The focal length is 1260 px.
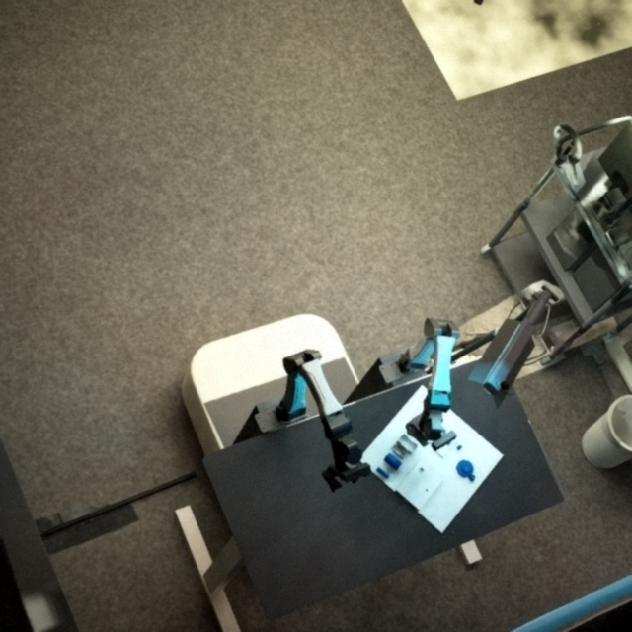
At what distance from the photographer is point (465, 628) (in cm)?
514.2

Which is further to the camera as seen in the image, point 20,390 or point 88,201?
point 88,201

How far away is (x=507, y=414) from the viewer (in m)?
4.594

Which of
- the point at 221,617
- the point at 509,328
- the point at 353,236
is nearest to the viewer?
the point at 509,328

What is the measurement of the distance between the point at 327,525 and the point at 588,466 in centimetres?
174.0

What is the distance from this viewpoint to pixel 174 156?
18.635 ft

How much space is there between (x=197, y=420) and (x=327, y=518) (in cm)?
99.0

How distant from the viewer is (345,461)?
397.6 cm

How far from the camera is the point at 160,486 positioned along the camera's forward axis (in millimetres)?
5049

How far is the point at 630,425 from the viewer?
5.551m

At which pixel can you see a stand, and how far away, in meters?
(503,345), 4.005 meters

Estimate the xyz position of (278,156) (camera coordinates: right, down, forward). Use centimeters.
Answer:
(-17.0, -73.4, 581.0)

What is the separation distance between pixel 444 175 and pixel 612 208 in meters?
1.206

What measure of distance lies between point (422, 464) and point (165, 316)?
1.482m

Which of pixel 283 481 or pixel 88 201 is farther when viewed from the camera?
pixel 88 201

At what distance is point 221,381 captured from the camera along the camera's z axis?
499.4 cm

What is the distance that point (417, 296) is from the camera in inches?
224.17

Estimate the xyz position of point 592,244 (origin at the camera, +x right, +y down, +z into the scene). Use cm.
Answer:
(112.6, -29.2, 515.0)
